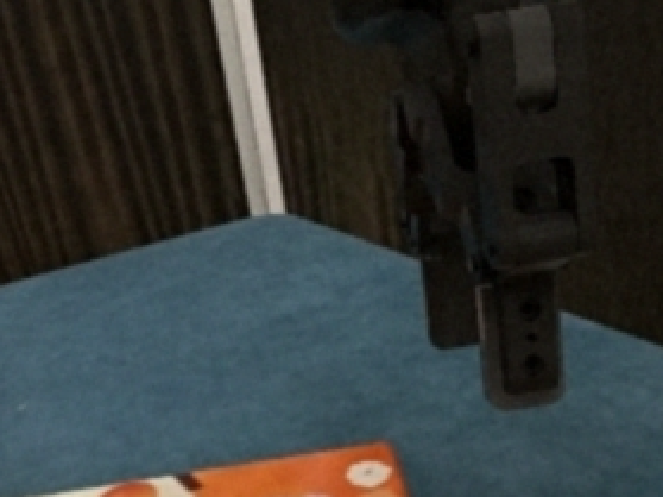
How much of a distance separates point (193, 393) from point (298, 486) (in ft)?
0.65

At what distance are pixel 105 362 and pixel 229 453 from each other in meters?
0.19

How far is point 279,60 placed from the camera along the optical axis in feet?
2.96

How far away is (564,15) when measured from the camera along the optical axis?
0.562ft

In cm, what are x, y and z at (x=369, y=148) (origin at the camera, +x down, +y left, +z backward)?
(-11.8, -4.5, -92.2)

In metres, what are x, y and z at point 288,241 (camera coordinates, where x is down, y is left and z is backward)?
(-0.002, 0.050, -0.775)

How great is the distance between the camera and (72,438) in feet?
1.38

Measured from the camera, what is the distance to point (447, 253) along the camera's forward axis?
282 millimetres

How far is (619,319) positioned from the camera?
95.3 cm

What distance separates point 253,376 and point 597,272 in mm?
617

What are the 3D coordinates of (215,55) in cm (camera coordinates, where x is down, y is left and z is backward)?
(-22.7, 14.7, -89.7)

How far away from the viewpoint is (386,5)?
0.21 m

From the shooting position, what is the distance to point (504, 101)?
171 mm

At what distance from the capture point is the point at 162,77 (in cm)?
88.4

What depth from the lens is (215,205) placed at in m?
0.94
